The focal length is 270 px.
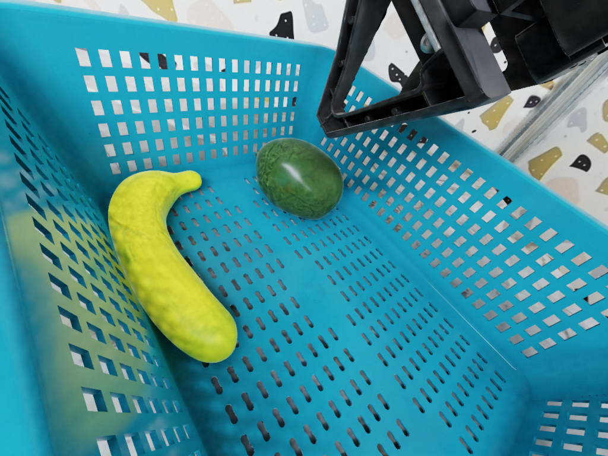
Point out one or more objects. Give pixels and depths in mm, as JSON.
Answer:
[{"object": "dark green fruit", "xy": [299, 186], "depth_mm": 203}, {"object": "turquoise plastic basket", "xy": [40, 137], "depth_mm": 136}, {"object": "yellow banana", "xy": [160, 289], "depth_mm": 134}]

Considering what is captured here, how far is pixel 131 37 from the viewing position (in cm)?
16.0

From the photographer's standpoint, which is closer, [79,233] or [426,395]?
[79,233]

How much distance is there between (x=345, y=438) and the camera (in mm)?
139

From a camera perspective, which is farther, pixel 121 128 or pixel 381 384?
pixel 121 128

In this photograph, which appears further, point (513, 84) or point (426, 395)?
point (426, 395)

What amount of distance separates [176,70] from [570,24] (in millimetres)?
201

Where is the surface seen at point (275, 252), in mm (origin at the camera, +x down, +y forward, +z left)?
(19, 204, 22)

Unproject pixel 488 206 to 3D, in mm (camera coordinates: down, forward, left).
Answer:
(-15, 195, -132)

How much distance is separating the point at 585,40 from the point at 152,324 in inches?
7.72

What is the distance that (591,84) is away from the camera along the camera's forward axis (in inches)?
14.70

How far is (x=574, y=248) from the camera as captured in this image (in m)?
0.168

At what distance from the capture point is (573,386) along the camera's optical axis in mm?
170

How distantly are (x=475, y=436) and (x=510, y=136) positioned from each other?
474 mm

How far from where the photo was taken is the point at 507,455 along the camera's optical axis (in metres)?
0.155

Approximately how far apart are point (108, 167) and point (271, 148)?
114 millimetres

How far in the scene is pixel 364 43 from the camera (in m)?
0.107

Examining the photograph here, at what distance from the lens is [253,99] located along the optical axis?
23.2 centimetres
